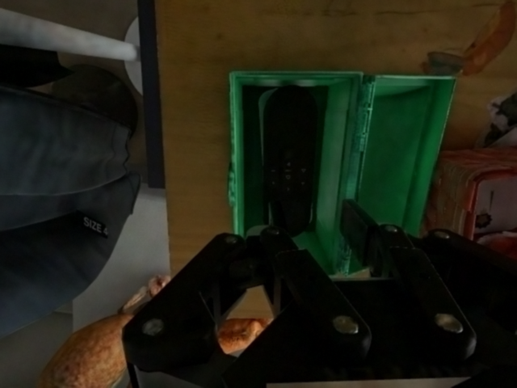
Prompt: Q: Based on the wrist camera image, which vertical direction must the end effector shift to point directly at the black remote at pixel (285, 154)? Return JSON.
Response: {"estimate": "up"}

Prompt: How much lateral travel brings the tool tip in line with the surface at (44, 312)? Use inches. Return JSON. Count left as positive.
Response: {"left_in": 10.0}

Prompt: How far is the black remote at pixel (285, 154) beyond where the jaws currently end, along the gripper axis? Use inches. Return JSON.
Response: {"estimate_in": 1.9}

